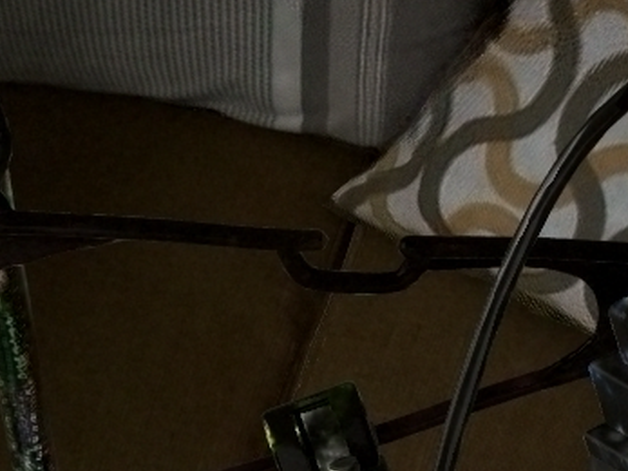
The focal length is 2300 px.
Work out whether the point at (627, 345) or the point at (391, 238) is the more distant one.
The point at (391, 238).
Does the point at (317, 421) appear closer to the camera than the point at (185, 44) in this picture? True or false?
True.
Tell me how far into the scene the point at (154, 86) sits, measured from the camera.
1.98 metres.
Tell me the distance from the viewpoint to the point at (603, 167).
1.74 metres.
